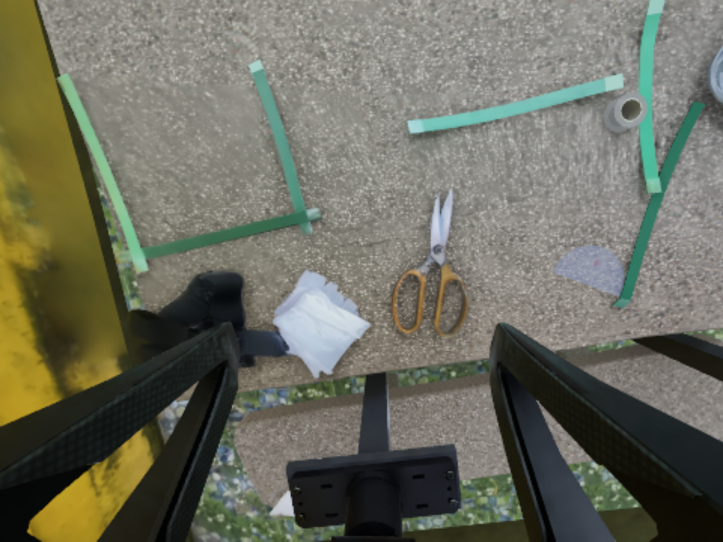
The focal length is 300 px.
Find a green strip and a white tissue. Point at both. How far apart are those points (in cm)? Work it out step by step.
Green strip: pixel (654, 199), depth ~ 39.7 cm
White tissue: pixel (321, 325), depth ~ 40.9 cm
Difference in the image plane ~ 48.0 cm
Depth difference = 40.9 - 39.7 = 1.2 cm
Distance = sqrt(difference in the image plane**2 + depth difference**2) = sqrt(48.0**2 + 1.2**2) = 48.0 cm
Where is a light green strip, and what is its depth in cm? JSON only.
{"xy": [118, 200], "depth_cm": 40.4}
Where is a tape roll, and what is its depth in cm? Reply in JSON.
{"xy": [627, 100], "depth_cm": 36.4}
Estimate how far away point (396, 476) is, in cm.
35.2
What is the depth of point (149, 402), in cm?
6.2
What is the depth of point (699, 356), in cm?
54.5
